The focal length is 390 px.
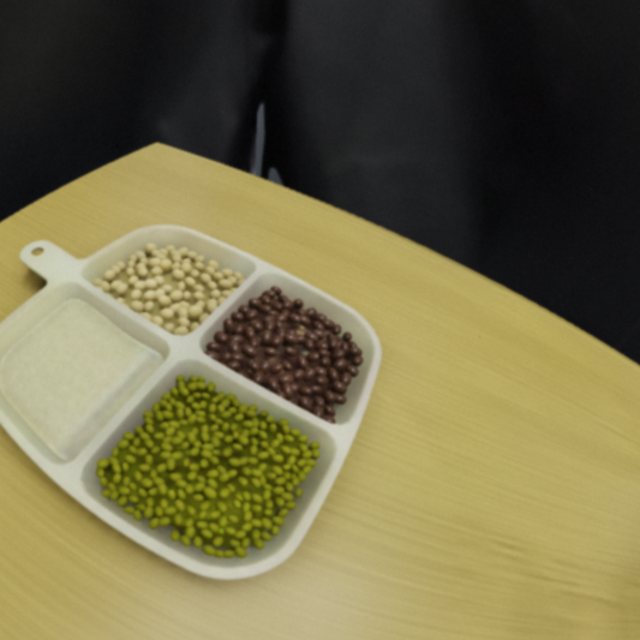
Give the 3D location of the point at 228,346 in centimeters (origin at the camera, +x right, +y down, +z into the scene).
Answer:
(-4.3, 1.3, 18.0)

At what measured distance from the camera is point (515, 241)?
0.692m

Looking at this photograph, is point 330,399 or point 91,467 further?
point 330,399

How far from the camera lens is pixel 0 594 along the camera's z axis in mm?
82

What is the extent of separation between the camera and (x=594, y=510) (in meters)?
0.184

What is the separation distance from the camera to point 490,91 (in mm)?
531

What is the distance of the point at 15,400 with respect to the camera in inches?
5.04

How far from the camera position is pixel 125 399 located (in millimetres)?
148

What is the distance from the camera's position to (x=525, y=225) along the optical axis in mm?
667

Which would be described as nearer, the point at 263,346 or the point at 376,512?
the point at 376,512

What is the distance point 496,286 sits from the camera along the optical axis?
0.334 m

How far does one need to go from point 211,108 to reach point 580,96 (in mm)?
622

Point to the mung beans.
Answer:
(186,450)

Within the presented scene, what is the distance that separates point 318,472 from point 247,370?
0.060 m

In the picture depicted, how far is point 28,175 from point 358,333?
339 mm

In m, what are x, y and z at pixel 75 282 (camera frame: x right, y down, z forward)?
(-0.124, -0.019, 0.170)

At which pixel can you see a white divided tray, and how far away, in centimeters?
(335, 449), 15.3 centimeters

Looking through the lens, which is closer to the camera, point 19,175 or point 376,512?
point 376,512

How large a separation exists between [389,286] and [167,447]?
0.195 metres
